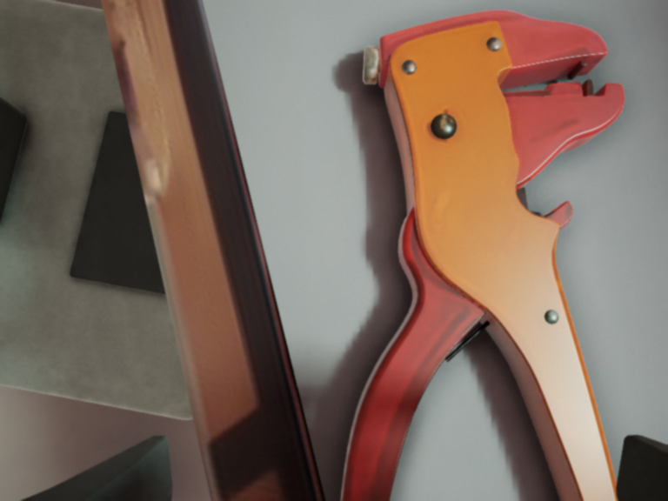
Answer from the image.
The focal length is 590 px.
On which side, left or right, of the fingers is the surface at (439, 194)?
My answer: right.
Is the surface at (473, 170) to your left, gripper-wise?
no
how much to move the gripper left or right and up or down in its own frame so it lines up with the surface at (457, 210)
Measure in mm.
To center the surface at (457, 210) on the tool axis, the gripper moves 22 millimetres to the right and 37 millimetres up.
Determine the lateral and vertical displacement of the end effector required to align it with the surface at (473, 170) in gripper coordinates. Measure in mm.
It's 27 millimetres to the right and 47 millimetres up in the gripper's frame.
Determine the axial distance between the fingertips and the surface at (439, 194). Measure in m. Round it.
About 0.06 metres.
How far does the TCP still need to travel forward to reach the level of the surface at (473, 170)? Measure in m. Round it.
Still 0.07 metres.
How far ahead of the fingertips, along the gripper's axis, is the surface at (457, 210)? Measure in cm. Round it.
The surface at (457, 210) is 6 centimetres ahead.
